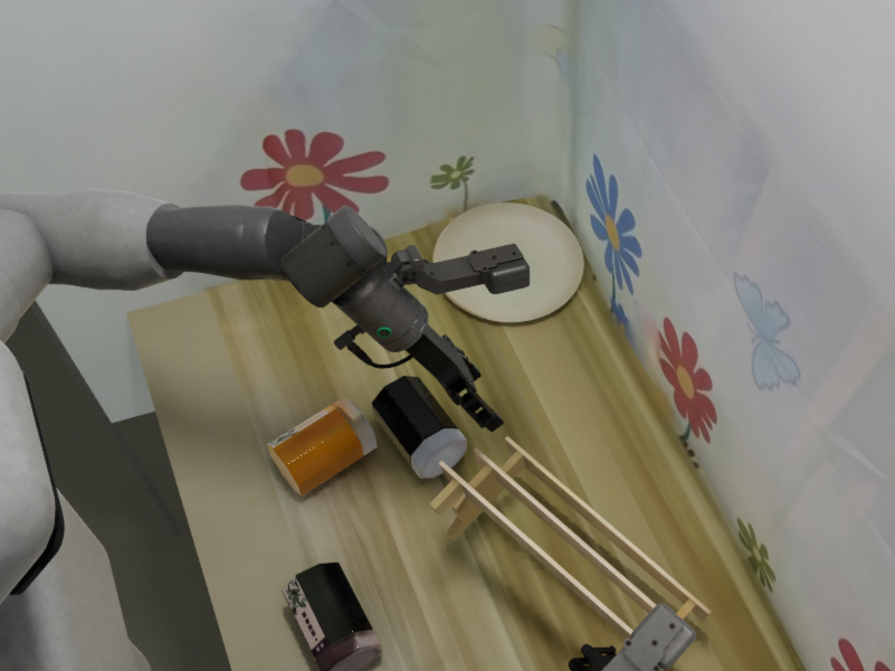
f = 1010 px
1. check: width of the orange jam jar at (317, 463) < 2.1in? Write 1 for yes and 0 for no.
0
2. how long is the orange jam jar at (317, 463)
4.1in
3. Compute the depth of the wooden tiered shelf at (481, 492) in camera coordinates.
44.9in
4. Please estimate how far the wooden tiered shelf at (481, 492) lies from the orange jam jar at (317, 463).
8.3in
